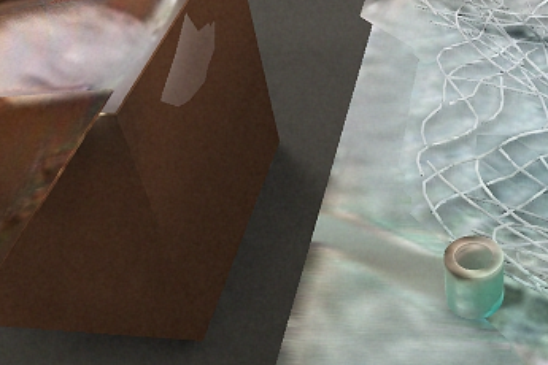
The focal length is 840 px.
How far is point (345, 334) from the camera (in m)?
0.750
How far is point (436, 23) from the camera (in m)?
1.092
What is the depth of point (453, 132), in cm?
94.2
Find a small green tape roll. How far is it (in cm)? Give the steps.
Position in the image: (477, 273)
Edge pixels: (473, 235), (473, 318)
Size in the image = 318 − 235 = 83 px
Physical size ≈ 7.4 cm
Depth = focal length × physical size / size in the image = 840 × 7.4 / 83 = 74.9 cm
